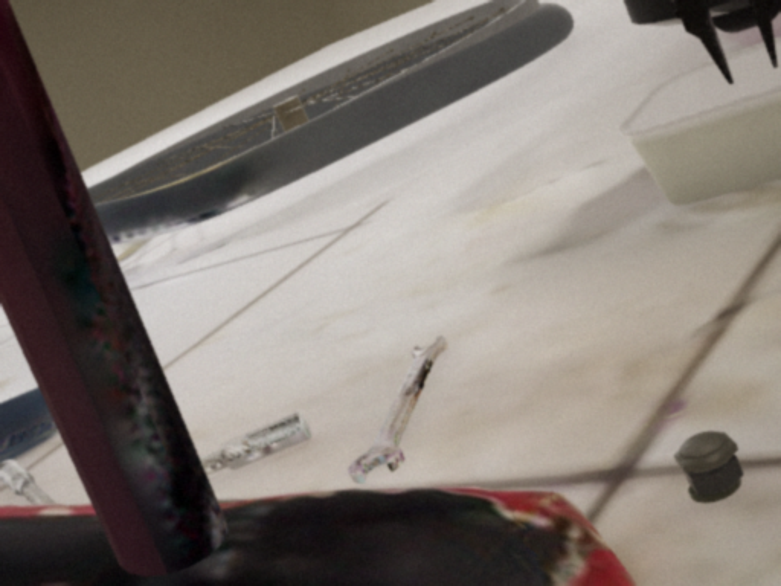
Q1. the depth at the silver wrench at [404, 399] (mm)? Number only.
A1. 544

Q2. I need the width of the grey hexagonal fastener at [714, 452]. Measure in mm. Number only.
A2. 17

Q3. Which is more close to camera, the grey hexagonal fastener at [714, 452] or the bicycle wheel?
A3. grey hexagonal fastener

